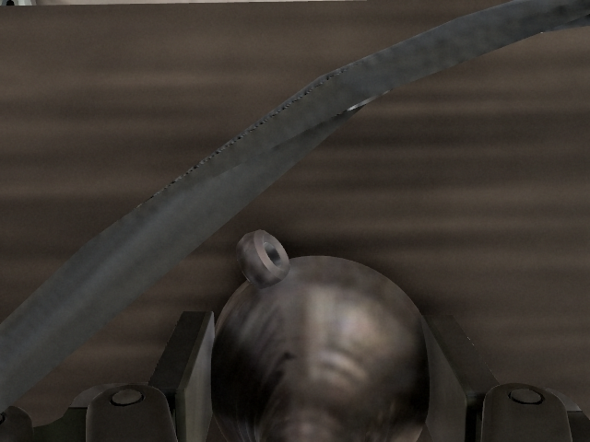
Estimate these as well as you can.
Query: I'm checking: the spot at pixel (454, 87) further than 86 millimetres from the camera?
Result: yes
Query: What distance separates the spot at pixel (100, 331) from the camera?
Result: 158 millimetres
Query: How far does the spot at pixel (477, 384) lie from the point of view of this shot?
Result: 107 millimetres
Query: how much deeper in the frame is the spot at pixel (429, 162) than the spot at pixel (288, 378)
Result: 33 millimetres
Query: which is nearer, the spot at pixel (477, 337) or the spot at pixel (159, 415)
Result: the spot at pixel (159, 415)
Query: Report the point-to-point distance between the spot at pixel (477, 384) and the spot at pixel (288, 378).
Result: 34 millimetres
